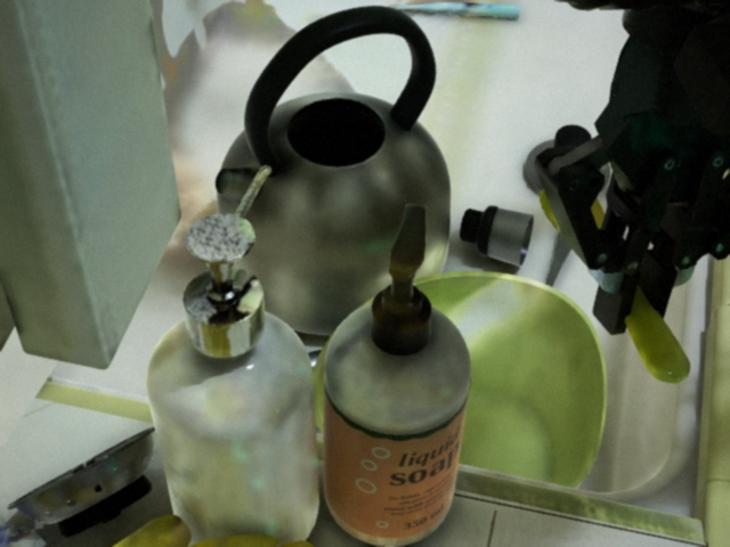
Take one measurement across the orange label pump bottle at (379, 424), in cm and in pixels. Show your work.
Actual size ≈ 6.5 cm
Opposite edges: (323, 422), (462, 429)
Size in the image = √((462 − 323)² + (429 − 422)²) = 139 px
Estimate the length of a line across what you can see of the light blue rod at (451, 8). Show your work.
Actual size ≈ 12.0 cm
Opposite edges: (396, 6), (520, 11)
Size in the image = √((520 − 396)² + (11 − 6)²) = 124 px
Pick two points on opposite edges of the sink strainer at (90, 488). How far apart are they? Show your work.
Actual size ≈ 3.2 cm
Opposite edges: (78, 463), (107, 521)
Size in the image = √((107 − 78)² + (521 − 463)²) = 65 px
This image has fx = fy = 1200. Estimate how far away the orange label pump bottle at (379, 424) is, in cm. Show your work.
Depth = focal length × actual size ÷ size in the image = 1200 × 6.5 ÷ 139 = 56.1 cm
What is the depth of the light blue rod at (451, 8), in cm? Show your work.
Depth = focal length × actual size ÷ size in the image = 1200 × 12.0 ÷ 124 = 116.1 cm
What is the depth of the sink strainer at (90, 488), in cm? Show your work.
Depth = focal length × actual size ÷ size in the image = 1200 × 3.2 ÷ 65 = 59.1 cm
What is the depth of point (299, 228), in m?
0.852
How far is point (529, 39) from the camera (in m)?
1.162
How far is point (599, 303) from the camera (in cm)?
62.1
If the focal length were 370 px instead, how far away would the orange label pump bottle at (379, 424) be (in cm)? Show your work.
Depth = focal length × actual size ÷ size in the image = 370 × 6.5 ÷ 139 = 17.3 cm
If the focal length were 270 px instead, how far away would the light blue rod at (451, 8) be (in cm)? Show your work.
Depth = focal length × actual size ÷ size in the image = 270 × 12.0 ÷ 124 = 26.1 cm
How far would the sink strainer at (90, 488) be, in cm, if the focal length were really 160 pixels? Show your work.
Depth = focal length × actual size ÷ size in the image = 160 × 3.2 ÷ 65 = 7.9 cm
